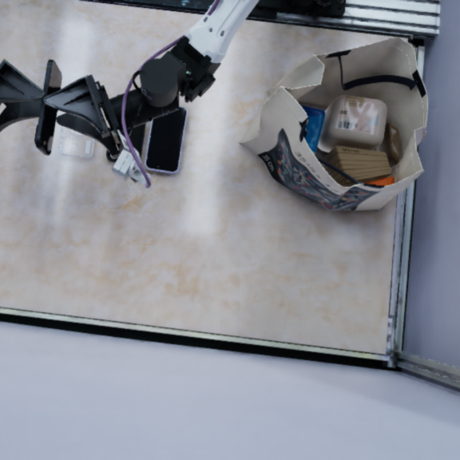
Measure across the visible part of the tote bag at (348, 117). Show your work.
Physical size ≈ 30.3 cm
Edges: (297, 65), (411, 182)
Size in the image = √((411 − 297)² + (182 − 65)²) = 163 px
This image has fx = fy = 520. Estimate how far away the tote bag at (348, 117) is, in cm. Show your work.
Distance from the camera = focal length × physical size ÷ size in the image = 520 × 30.3 ÷ 163 = 96.7 cm
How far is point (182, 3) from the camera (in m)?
1.181
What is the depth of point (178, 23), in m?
1.180
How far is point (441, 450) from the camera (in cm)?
45.7
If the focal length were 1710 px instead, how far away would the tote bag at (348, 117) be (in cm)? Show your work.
Distance from the camera = focal length × physical size ÷ size in the image = 1710 × 30.3 ÷ 163 = 317.9 cm
